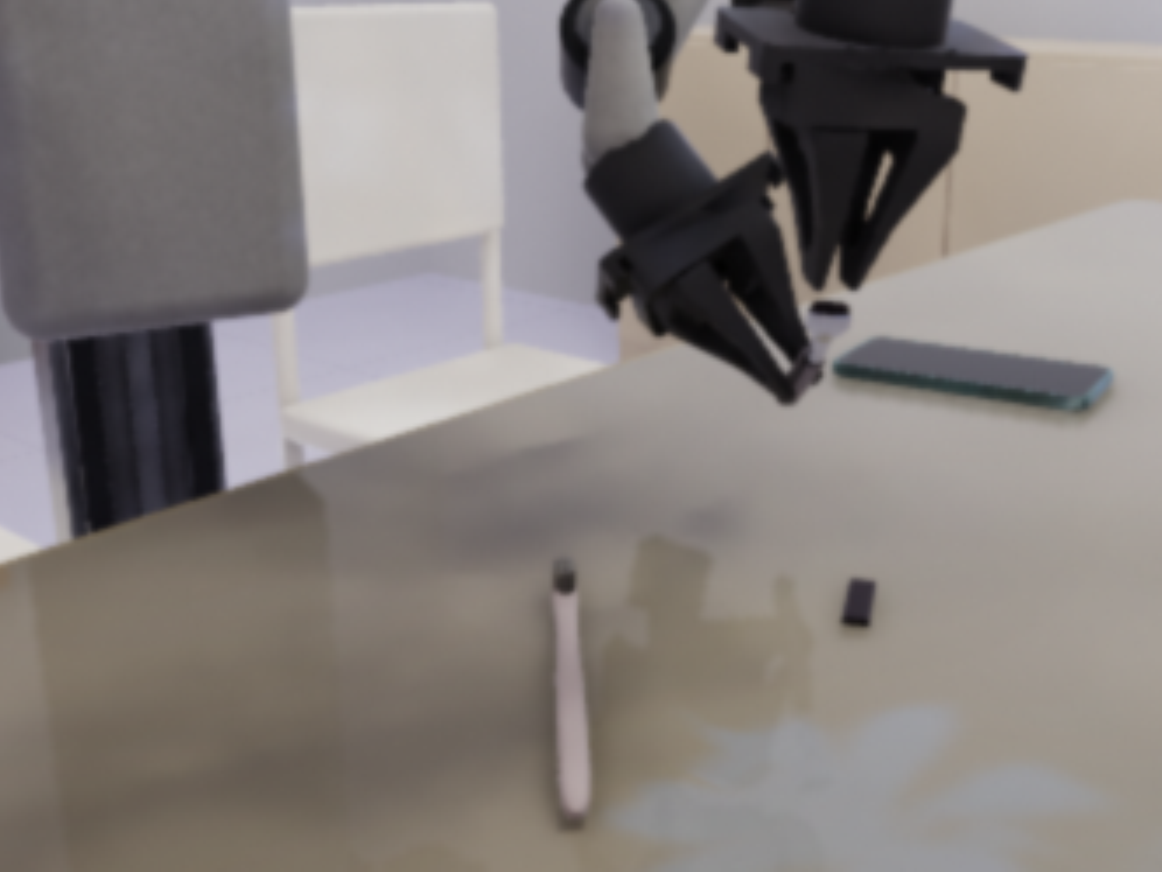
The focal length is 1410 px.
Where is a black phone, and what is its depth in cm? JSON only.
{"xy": [1090, 379], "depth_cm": 89.0}
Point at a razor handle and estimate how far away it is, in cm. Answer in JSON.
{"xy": [827, 323], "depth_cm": 61.5}
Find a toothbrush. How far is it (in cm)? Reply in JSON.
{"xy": [572, 688], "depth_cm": 50.9}
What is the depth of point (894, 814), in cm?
45.3
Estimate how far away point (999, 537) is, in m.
0.671
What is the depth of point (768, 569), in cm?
63.4
